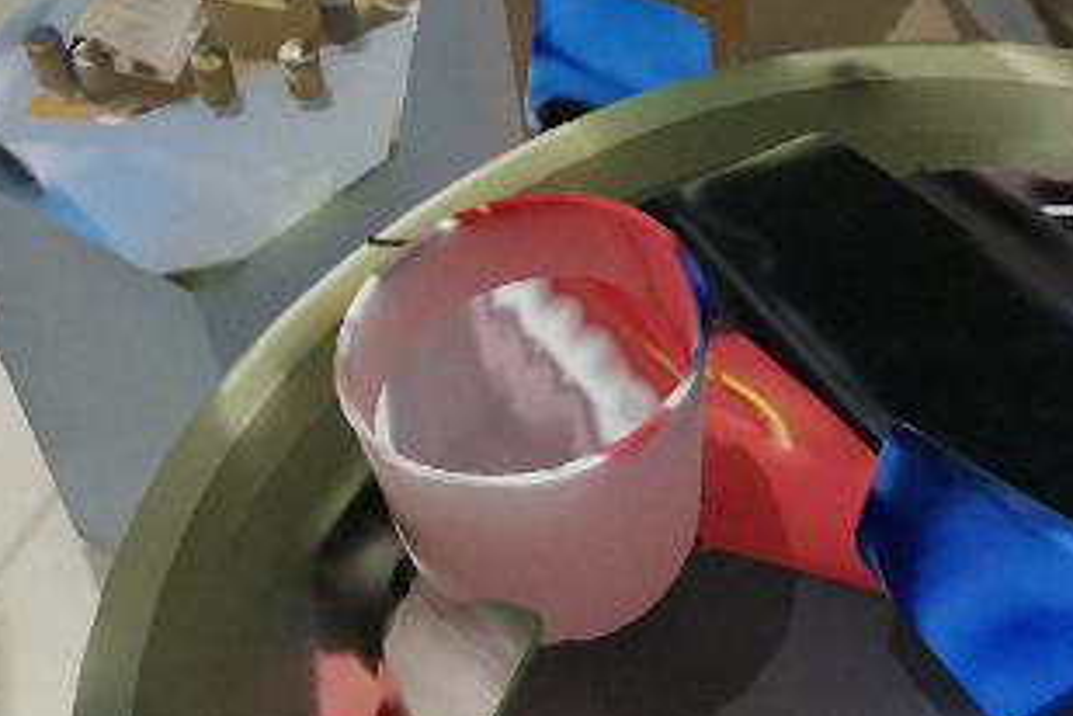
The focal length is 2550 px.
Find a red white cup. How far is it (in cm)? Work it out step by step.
Location: (435, 359)
Edges: (341, 403), (704, 425)
Size in the image = √((704 − 341)² + (425 − 403)²) = 364 px
Real size ≈ 9.7 cm
Distance from the camera = focal length × real size ÷ size in the image = 2550 × 9.7 ÷ 364 = 68.0 cm
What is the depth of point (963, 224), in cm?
80.8
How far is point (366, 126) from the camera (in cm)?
80.3
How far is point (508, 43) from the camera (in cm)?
102.5
